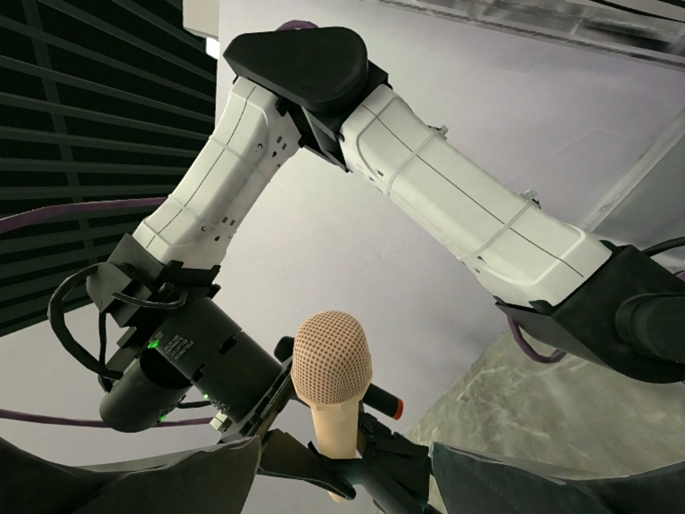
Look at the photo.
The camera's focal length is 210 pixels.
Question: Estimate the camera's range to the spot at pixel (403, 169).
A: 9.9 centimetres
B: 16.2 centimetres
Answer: B

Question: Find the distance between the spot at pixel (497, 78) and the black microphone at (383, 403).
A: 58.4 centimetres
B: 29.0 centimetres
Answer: A

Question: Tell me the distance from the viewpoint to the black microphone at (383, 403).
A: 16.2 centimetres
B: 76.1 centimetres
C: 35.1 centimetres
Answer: C

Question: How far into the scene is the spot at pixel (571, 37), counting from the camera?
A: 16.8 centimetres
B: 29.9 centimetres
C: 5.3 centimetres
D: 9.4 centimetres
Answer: B

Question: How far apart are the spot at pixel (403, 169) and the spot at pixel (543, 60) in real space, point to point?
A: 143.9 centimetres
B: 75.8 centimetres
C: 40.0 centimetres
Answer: C

